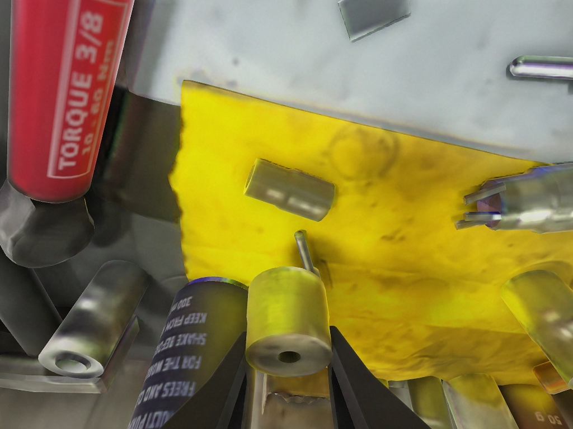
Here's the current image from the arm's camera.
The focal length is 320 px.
[request] how to center the jaws on the pronged metal cylinder @ column 540, row 196? left or right, up or down, how much
Answer in millimeters.
[reply] 101 mm to the right, 54 mm up
[request] Where does the torque wrench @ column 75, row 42 sit laterally compared with the fingertips? Answer in millimeters.
[reply] 60 mm to the left
